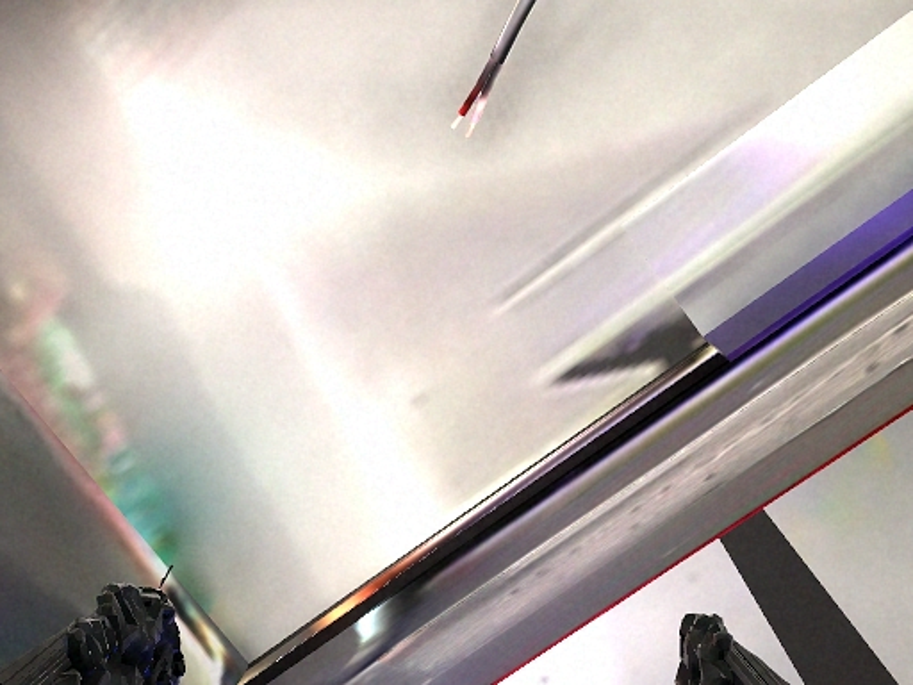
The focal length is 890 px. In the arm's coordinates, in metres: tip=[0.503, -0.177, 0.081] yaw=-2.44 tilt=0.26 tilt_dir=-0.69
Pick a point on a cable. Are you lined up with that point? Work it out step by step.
Cable: at (521, 11)
Where the gripper would land: (470, 381)
Offset right in the picture ≈ 0.005 m
Offset up in the picture ≈ 0.081 m
Picture right, in the arm's axes = (cos(yaw), sin(yaw)) = (cos(-2.44), sin(-2.44)) = (-0.764, -0.645)
Picture up, in the arm's axes = (-sin(yaw), cos(yaw)) = (0.645, -0.764)
Move = offset right × picture right + offset up × picture up = 0.005 × (-0.764, -0.645) + 0.081 × (0.645, -0.764) = (0.048, -0.065) m
New position = tip + move = (0.503, -0.177) + (0.048, -0.065) = (0.551, -0.242) m
Length of the move = √(0.048² + (-0.065)²) = 0.081 m
Lined up (within 0.02 m)? 0.081 ≥ 0.02, so no
